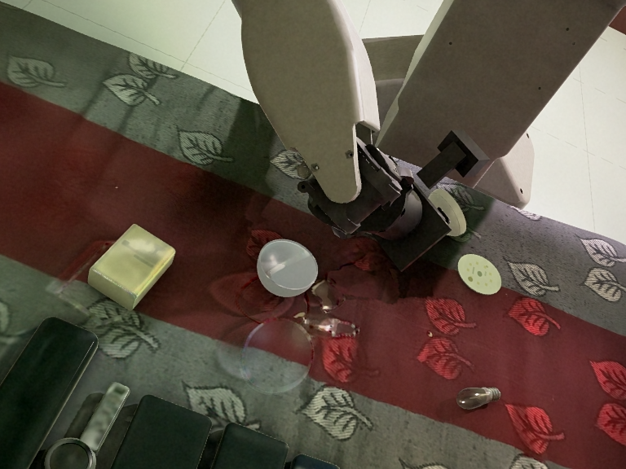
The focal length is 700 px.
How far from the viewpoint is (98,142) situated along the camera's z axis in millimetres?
729

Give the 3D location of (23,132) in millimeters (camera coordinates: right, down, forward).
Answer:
(-291, -103, 704)

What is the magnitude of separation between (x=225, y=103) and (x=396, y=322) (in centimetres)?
33.6

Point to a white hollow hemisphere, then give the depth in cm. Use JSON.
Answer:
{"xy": [284, 274], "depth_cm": 70.2}

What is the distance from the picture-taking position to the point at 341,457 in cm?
60.6

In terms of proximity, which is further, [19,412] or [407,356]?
[407,356]

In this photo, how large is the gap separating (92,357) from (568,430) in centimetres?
47.2

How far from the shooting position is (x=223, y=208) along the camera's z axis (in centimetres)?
73.4

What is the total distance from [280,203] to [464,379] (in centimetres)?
26.7

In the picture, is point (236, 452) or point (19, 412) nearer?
point (19, 412)

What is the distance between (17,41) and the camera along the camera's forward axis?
0.78 metres

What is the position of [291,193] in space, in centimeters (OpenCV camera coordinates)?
(-2.4, -4.6, 78.2)

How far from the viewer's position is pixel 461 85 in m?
0.98

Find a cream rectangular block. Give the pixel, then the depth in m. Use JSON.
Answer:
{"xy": [126, 263], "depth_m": 0.619}

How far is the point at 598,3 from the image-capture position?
85.4 centimetres

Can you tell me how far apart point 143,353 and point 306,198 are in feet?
0.89

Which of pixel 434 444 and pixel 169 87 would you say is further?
pixel 169 87

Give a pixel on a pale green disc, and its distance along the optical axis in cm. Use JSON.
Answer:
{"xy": [487, 276], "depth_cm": 80.5}

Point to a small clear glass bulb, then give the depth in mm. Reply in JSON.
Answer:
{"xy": [482, 396], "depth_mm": 674}

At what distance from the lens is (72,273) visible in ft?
2.04

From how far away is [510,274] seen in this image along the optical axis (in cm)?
82.1
